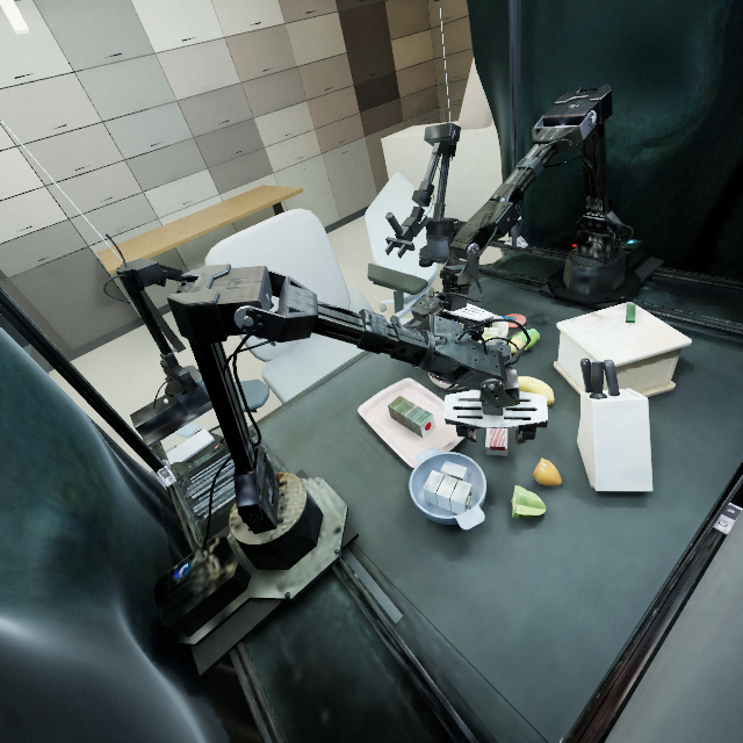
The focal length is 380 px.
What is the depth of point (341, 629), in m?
0.525
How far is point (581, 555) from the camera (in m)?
0.524
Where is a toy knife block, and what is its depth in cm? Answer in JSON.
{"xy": [610, 449], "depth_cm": 55.1}
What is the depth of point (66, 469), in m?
0.501
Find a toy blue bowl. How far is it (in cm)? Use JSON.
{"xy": [427, 462], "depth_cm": 64.5}
